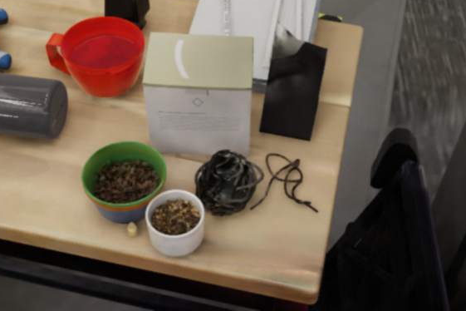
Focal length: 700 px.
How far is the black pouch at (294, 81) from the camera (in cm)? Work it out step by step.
Physical size ~ 16.0 cm
Edges: (284, 136), (302, 40)
Size in the image = sqrt((302 - 284)**2 + (136 - 40)**2) = 98 px
Distance = focal length * physical size / size in the image = 700 * 16.0 / 98 = 114.3 cm
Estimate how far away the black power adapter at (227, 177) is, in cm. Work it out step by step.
Physical size ~ 10.0 cm
Edges: (206, 212), (242, 155)
Size in the image = sqrt((242 - 206)**2 + (212 - 155)**2) = 67 px
Distance = focal length * physical size / size in the image = 700 * 10.0 / 67 = 104.5 cm
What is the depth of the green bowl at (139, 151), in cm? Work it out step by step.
Physical size ~ 12.0 cm
Edges: (81, 174), (166, 174)
Size in the image = 166 - 81 = 85 px
Distance = focal length * physical size / size in the image = 700 * 12.0 / 85 = 98.8 cm
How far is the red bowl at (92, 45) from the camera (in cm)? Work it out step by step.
Physical size ~ 14.1 cm
Edges: (95, 17), (95, 96)
Size in the image = 96 - 17 = 79 px
Distance = focal length * physical size / size in the image = 700 * 14.1 / 79 = 124.9 cm
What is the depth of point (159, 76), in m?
1.005
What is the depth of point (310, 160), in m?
1.113
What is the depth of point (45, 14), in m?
1.323
